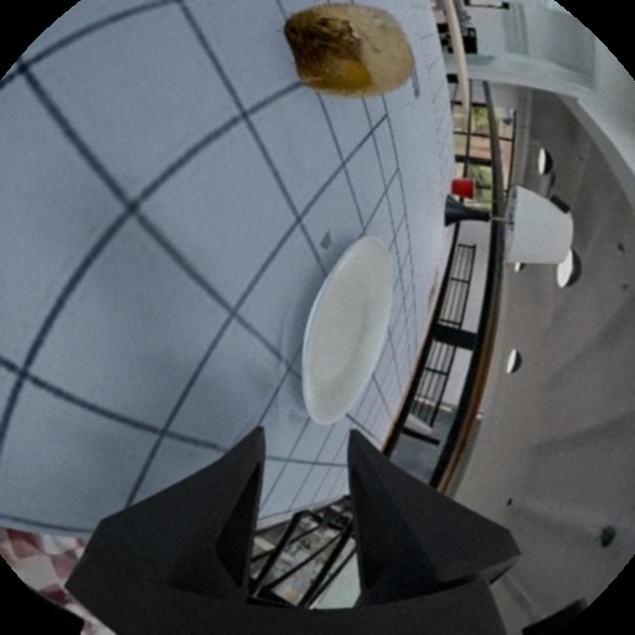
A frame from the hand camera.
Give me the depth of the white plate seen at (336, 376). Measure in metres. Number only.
0.244

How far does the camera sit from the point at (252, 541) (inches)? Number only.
2.8

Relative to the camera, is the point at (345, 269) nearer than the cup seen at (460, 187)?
Yes

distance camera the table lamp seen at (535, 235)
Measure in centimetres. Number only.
49.4

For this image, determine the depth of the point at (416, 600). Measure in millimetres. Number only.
22

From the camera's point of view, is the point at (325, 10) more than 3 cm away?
Yes

